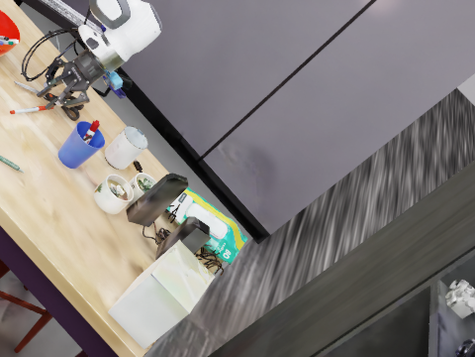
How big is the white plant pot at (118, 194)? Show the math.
True size ≈ 7.9 cm
Edge pixels: (101, 182), (125, 206)
Size in pixels = √((125 − 101)² + (206 − 182)²) = 34 px
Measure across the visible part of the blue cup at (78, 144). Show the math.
True size ≈ 7.3 cm
Edge pixels: (67, 136), (92, 155)
Size in pixels = √((92 − 67)² + (155 − 136)²) = 31 px
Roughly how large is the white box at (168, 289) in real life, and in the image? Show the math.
True size ≈ 21.7 cm
Edge pixels: (126, 331), (199, 260)
Size in pixels = √((199 − 126)² + (331 − 260)²) = 102 px
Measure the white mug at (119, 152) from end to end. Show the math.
True size ≈ 11.6 cm
Edge pixels: (108, 164), (141, 132)
Size in pixels = √((141 − 108)² + (164 − 132)²) = 46 px
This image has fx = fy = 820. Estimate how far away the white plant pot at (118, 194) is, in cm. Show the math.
Depth = focal length × true size ÷ size in pixels = 820 × 7.9 ÷ 34 = 190.5 cm
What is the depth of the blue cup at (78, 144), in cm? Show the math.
Depth = focal length × true size ÷ size in pixels = 820 × 7.3 ÷ 31 = 193.1 cm
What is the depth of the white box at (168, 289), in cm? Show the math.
Depth = focal length × true size ÷ size in pixels = 820 × 21.7 ÷ 102 = 174.5 cm
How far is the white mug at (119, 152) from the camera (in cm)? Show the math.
Depth = focal length × true size ÷ size in pixels = 820 × 11.6 ÷ 46 = 206.8 cm
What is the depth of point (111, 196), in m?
1.917
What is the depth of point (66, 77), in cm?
200.3
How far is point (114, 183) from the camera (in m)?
1.976
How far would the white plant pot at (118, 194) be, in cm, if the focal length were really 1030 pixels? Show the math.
Depth = focal length × true size ÷ size in pixels = 1030 × 7.9 ÷ 34 = 239.3 cm
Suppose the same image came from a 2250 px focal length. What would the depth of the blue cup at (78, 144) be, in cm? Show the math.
Depth = focal length × true size ÷ size in pixels = 2250 × 7.3 ÷ 31 = 529.8 cm
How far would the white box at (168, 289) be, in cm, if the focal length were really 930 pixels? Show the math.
Depth = focal length × true size ÷ size in pixels = 930 × 21.7 ÷ 102 = 197.9 cm
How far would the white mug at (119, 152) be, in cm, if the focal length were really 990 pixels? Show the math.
Depth = focal length × true size ÷ size in pixels = 990 × 11.6 ÷ 46 = 249.7 cm
